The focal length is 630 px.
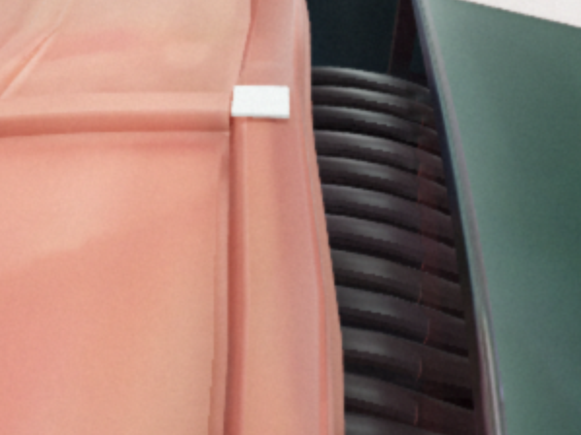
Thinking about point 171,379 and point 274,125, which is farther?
point 274,125

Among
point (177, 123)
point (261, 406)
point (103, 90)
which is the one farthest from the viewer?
point (103, 90)

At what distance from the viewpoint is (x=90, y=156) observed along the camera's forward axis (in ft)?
0.682

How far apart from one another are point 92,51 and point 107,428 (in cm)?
18.6

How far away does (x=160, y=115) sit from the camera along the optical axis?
0.211m

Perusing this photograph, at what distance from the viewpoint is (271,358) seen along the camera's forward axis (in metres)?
0.130

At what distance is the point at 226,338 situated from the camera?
0.506 feet

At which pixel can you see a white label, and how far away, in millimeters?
(263,98), 194 millimeters

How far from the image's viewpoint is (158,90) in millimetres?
243

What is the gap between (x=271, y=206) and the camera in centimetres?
16.1

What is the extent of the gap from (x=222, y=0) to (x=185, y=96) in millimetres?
109

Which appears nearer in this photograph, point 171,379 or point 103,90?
point 171,379

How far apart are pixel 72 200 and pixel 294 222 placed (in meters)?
0.079

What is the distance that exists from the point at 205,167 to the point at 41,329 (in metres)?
0.075

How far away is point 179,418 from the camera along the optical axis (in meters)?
0.144

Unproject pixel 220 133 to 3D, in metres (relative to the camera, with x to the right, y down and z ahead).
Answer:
(-0.024, -0.029, 0.215)

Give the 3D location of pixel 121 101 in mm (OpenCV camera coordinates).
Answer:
(-59, -41, 215)

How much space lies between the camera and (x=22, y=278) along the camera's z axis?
17.1cm
